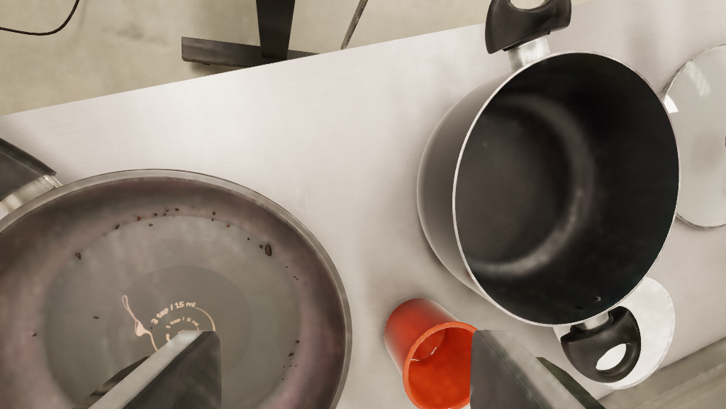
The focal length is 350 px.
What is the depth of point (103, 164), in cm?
30.8
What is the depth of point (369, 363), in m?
0.395
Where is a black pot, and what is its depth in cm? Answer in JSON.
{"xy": [544, 170], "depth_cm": 42.0}
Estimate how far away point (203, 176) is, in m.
0.276
